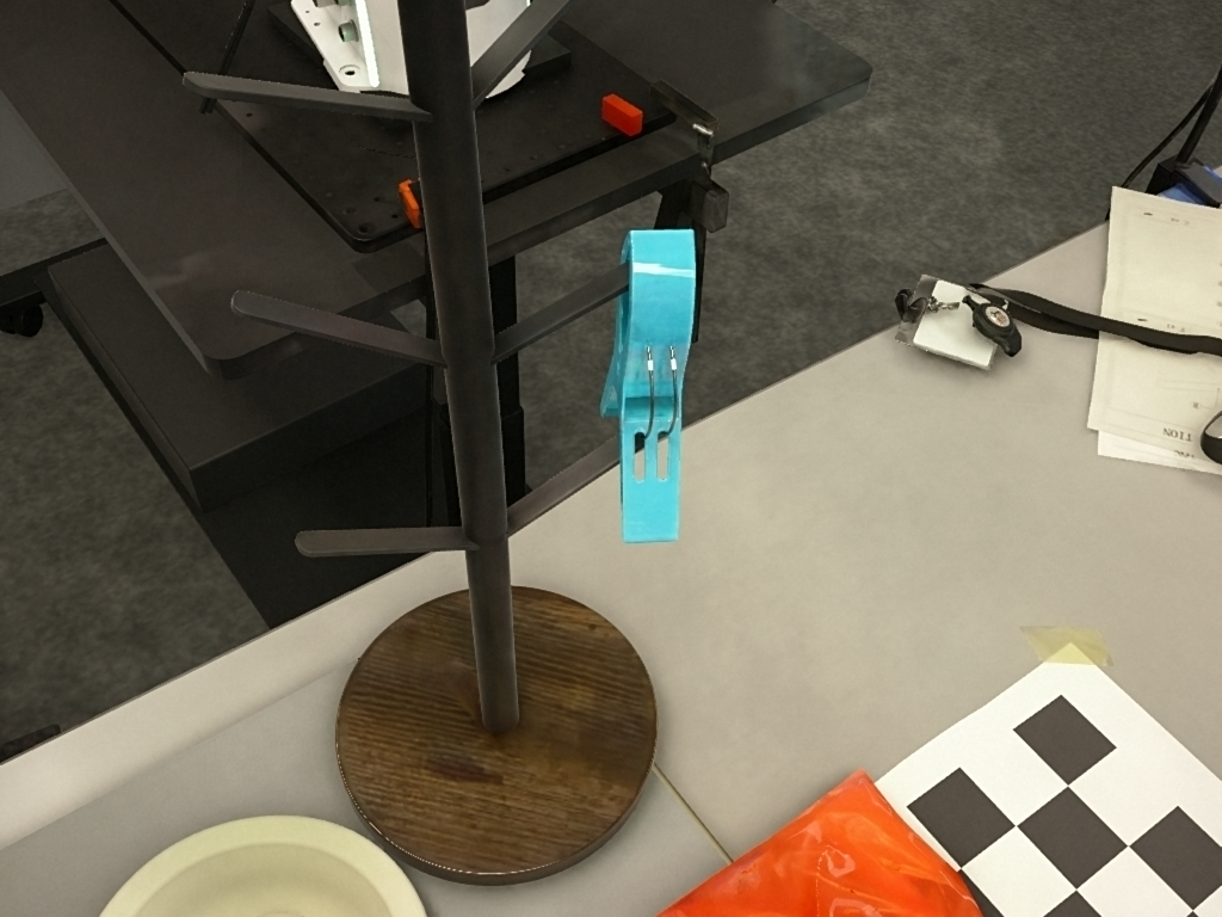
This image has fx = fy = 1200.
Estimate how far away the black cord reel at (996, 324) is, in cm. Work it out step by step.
Actual span ~ 5.3 cm
Edges: (964, 296), (1021, 346)
Apparent span = sqrt((1021 - 964)**2 + (346 - 296)**2) = 76 px
Depth = focal length * actual span / apparent span = 1200 * 5.3 / 76 = 83.7 cm
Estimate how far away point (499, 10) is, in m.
0.929
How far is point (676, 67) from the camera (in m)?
1.030
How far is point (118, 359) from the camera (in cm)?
161.8
